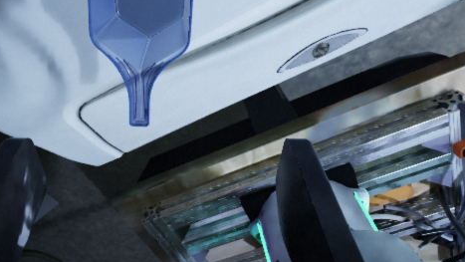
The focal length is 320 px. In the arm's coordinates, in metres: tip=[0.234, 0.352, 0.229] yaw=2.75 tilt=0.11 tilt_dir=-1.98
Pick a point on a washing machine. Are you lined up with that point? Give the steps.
Washing machine: pixel (184, 88)
Spot straight below the gripper: (176, 5)
Error right in the image ≈ 0.006 m
Error up in the image ≈ -0.091 m
Image right, in the arm's axes = (cos(yaw), sin(yaw)) = (cos(2.75), sin(2.75)) = (-0.924, 0.382)
Image up, in the arm's axes = (-sin(yaw), cos(yaw)) = (-0.382, -0.924)
Move = error right · image right + error up · image up = 0.006 · (-0.924, 0.382) + (-0.091) · (-0.382, -0.924) = (0.029, 0.086) m
Goal = tip + move = (0.234, 0.352) + (0.029, 0.086) = (0.263, 0.438) m
Length of the move = √(0.029² + 0.086²) = 0.091 m
Lined up (within 0.02 m)? 0.091 ≥ 0.02, so no
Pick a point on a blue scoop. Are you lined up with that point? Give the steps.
Blue scoop: pixel (128, 4)
Spot straight below the gripper: (176, 5)
Error right in the image ≈ -0.037 m
Error up in the image ≈ 0.001 m
Image right, in the arm's axes = (cos(yaw), sin(yaw)) = (cos(2.75), sin(2.75)) = (-0.924, 0.382)
Image up, in the arm's axes = (-sin(yaw), cos(yaw)) = (-0.382, -0.924)
Move = error right · image right + error up · image up = -0.037 · (-0.924, 0.382) + 0.001 · (-0.382, -0.924) = (0.034, -0.015) m
Goal = tip + move = (0.234, 0.352) + (0.034, -0.015) = (0.268, 0.337) m
Length of the move = √(0.034² + (-0.015)²) = 0.037 m
Lined up (within 0.02 m)? 0.037 ≥ 0.02, so no
